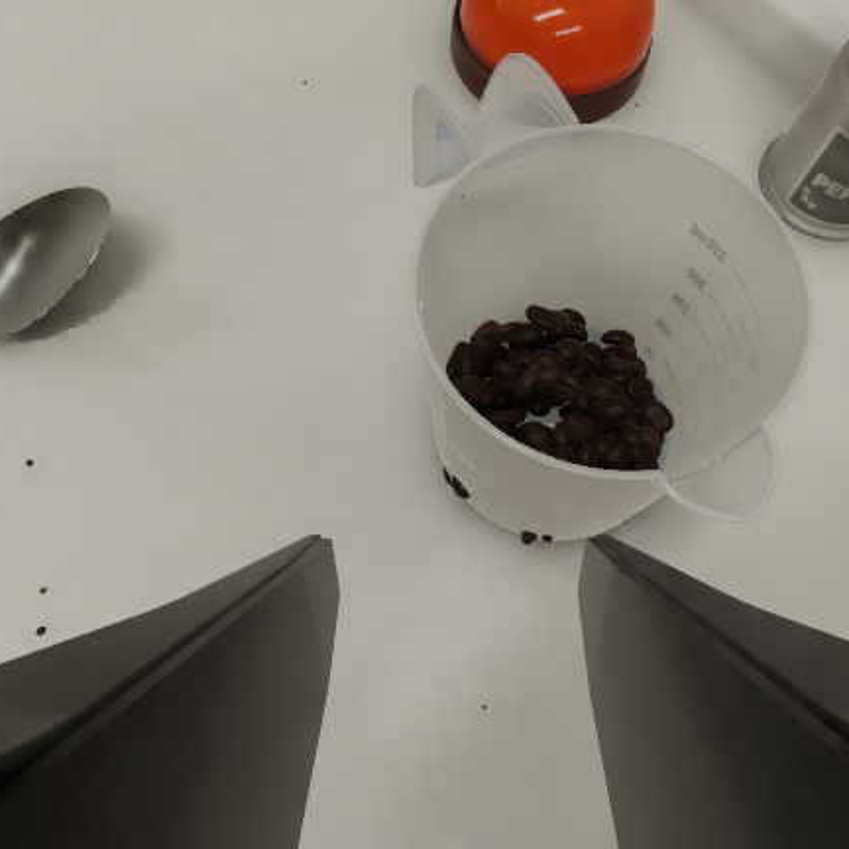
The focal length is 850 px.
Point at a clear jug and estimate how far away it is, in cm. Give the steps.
Location: (692, 219)
Endpoints: (410, 309), (807, 270)
Size in pixels = √((807 - 410)² + (309 - 270)²) = 399 px
Actual size ≈ 8.6 cm
Depth = focal length × actual size / size in pixels = 850 × 8.6 / 399 = 18.3 cm
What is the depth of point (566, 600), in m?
0.23
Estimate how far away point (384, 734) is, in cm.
21.8
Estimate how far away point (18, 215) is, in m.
0.25
